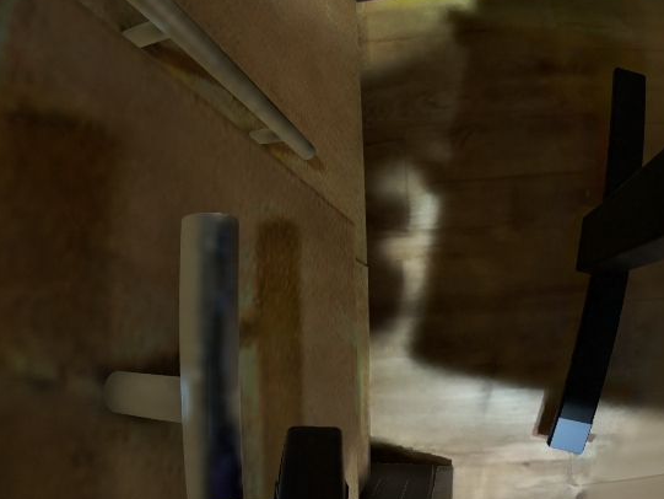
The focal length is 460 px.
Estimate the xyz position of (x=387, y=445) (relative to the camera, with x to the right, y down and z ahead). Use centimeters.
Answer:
(9.2, 32.4, 71.2)

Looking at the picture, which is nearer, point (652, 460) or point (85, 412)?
point (85, 412)

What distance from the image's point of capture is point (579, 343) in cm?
58.7

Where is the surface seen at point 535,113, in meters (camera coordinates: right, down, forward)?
(0.351, -0.235, 0.719)

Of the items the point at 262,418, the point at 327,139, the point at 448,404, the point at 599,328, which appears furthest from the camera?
the point at 448,404

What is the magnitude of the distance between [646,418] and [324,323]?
0.67 metres

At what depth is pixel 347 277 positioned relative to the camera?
30.7 cm

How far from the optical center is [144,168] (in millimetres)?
107

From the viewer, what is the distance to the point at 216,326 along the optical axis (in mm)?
82

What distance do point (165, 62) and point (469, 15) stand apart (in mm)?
760

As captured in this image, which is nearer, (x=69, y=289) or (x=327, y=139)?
(x=69, y=289)

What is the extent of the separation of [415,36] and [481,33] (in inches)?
4.95

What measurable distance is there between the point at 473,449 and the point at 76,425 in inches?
28.27

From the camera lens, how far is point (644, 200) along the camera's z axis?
1.148 feet

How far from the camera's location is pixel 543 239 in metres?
0.69

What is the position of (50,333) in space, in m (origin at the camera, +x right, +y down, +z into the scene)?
(-0.053, 0.016, 0.075)

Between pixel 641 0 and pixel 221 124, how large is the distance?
3.148ft

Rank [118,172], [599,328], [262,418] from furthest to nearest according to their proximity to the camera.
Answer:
[599,328]
[262,418]
[118,172]

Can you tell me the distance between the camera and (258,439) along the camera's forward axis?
0.521ft

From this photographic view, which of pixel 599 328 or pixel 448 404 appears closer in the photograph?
pixel 599 328

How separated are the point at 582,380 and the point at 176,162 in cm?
64.5

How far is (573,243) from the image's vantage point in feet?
2.22

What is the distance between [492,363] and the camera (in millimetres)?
687
